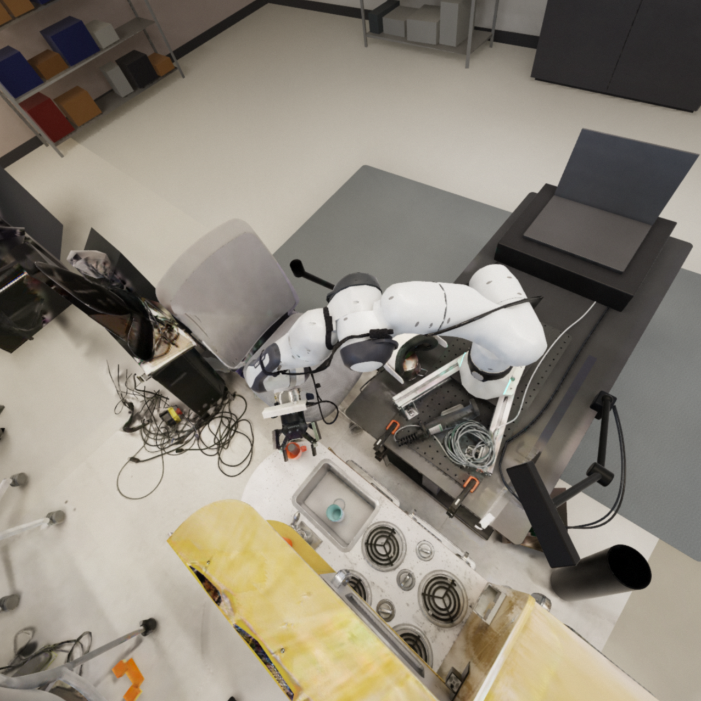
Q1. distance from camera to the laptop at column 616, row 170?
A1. Roughly 1.22 metres from the viewpoint.

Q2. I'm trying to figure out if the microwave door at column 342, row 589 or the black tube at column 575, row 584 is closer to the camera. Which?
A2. The microwave door sits closer.

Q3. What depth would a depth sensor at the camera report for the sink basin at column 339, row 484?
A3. Approximately 1.29 metres.

